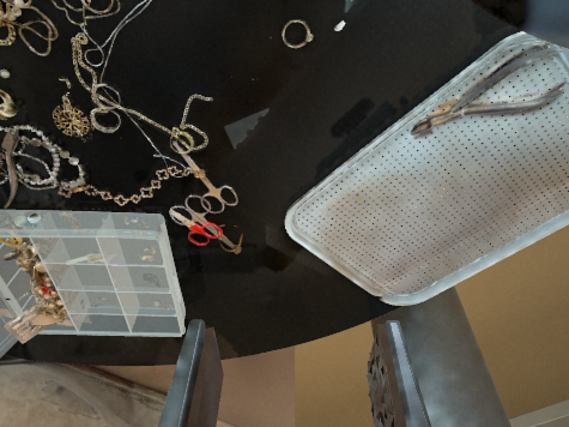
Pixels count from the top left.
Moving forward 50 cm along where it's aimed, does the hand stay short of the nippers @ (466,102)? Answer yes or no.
No
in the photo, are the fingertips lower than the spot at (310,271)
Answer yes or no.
Yes
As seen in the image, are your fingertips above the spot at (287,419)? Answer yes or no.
Yes
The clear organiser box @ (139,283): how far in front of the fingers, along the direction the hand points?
24.1 cm
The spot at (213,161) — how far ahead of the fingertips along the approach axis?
27.3 cm
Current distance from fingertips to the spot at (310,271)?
38.8 cm
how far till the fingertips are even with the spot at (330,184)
26.9 cm
